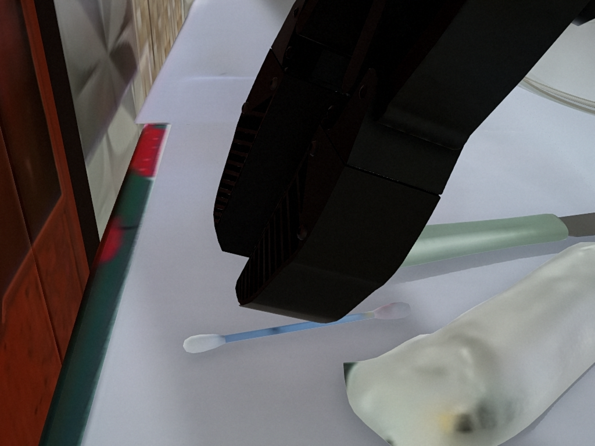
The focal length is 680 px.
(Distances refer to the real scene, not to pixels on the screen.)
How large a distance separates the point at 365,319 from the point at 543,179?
138 mm

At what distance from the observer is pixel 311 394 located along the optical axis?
214 millimetres

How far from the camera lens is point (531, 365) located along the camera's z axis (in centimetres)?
21.1

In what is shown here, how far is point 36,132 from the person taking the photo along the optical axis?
0.41m

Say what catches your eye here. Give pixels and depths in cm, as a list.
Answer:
- blue cotton swab [196,341]: 22.3 cm
- knife [483,238]: 26.9 cm

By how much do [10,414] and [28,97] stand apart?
7.09 inches

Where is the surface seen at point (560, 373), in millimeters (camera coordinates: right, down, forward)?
(82, 47, 214)

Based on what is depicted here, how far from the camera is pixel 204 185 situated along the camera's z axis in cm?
31.6

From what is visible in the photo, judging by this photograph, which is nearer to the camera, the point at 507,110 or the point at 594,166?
the point at 594,166

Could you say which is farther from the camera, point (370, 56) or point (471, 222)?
point (471, 222)

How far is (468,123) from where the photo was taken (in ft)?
0.50

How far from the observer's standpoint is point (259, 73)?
217 millimetres

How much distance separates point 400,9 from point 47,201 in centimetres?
33.0

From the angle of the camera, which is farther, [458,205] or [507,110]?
[507,110]

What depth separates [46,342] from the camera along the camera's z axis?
42.9 cm

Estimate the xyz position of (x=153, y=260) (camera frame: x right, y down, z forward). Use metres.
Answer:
(-0.057, 0.015, 0.269)

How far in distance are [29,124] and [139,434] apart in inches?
10.07

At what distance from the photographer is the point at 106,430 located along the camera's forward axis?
7.93 inches
